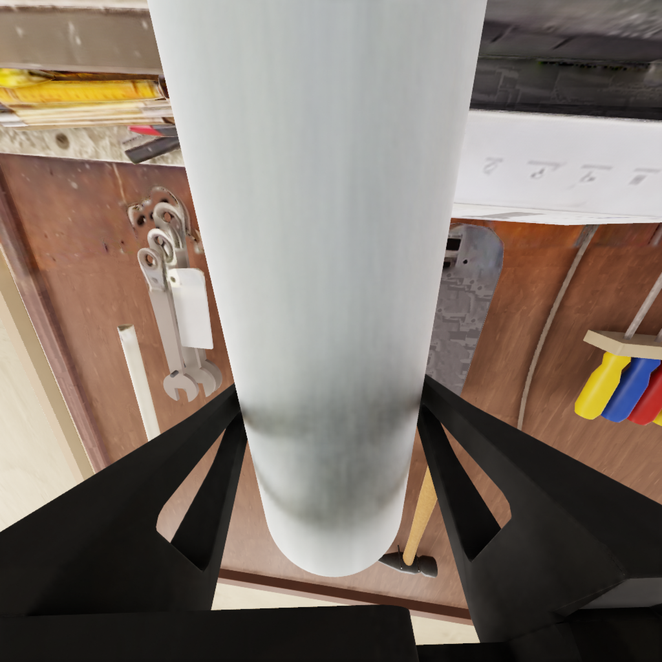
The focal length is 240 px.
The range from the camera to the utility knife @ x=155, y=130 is twenty-three centimetres.
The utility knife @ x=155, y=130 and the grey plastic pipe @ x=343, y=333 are thirty-one centimetres apart.
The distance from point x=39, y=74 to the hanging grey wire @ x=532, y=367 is fifty-nine centimetres.
